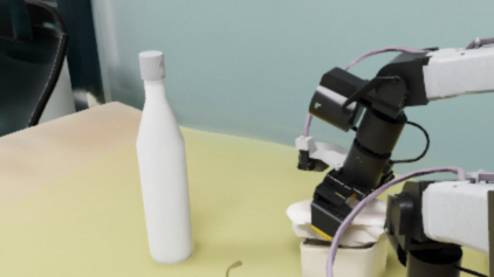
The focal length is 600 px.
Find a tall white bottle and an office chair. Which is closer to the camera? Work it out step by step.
Tall white bottle: pixel (166, 212), depth ≈ 93.1 cm
Office chair: pixel (26, 78), depth ≈ 205.1 cm
Compare the depths: 93.1 < 205.1
Closer: tall white bottle
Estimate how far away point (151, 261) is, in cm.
98.4
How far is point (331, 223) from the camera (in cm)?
83.2
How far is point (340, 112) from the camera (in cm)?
80.5
